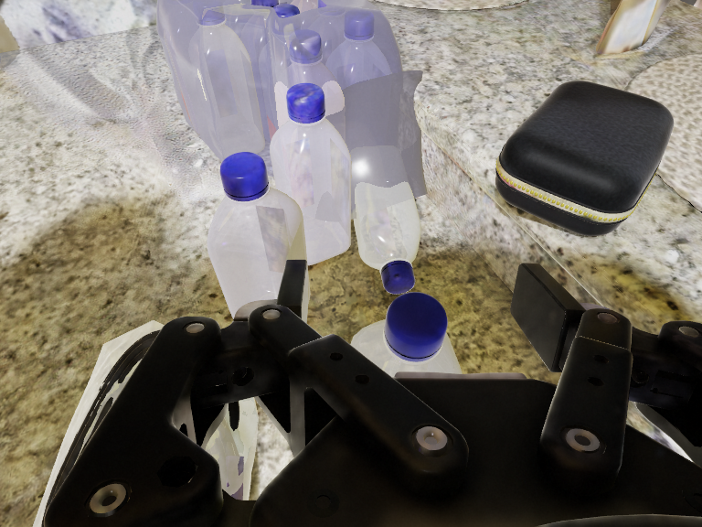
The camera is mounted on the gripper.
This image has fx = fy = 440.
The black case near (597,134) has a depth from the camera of thirty-two centimetres.
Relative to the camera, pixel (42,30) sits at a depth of seventy-five centimetres.
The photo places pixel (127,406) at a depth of eight centimetres.
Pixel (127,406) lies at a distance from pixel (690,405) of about fourteen centimetres.
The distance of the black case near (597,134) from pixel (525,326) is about twenty-three centimetres.
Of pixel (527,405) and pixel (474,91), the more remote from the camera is pixel (474,91).
